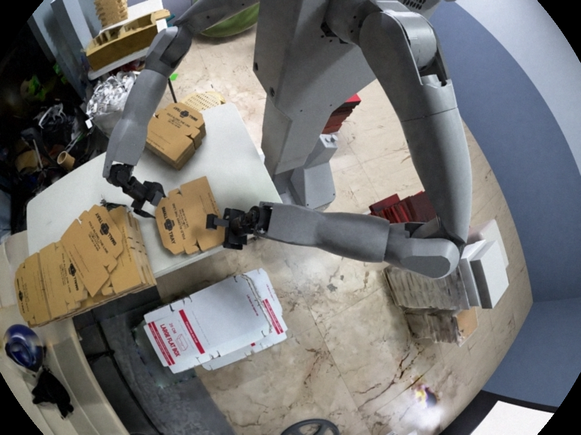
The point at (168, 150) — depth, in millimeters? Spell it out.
seven hundred seventeen millimetres
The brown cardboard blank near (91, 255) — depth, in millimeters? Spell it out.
five hundred eight millimetres
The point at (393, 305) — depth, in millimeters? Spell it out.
one thousand five hundred seventy-four millimetres
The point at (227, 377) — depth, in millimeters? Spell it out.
one thousand two hundred twenty-five millimetres
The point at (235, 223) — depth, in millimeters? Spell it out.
six hundred thirty-six millimetres
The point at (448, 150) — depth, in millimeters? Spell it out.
two hundred eighty-eight millimetres
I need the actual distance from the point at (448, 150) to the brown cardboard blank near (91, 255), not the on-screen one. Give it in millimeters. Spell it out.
nine hundred twenty-eight millimetres
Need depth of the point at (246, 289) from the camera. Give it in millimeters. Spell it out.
one thousand one hundred sixteen millimetres
